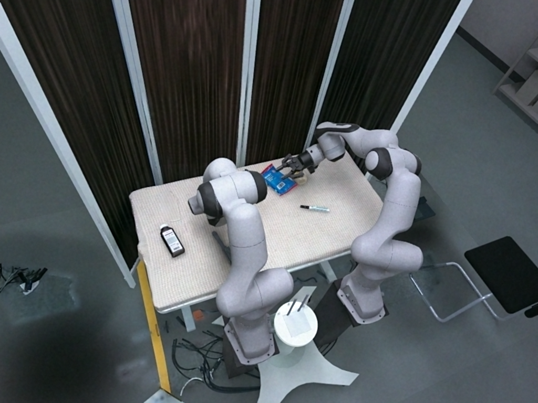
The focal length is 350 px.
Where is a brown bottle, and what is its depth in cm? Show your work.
Position in the image: (167, 239)
Endpoints: (163, 226), (179, 255)
Apparent size = √((179 − 163)² + (255 − 226)²) = 33 px
True size ≈ 15.0 cm
Distance = focal length × true size ÷ apparent size = 350 × 15.0 ÷ 33 = 159.1 cm
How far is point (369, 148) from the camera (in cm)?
134.5
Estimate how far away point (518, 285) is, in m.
1.912
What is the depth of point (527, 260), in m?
2.017
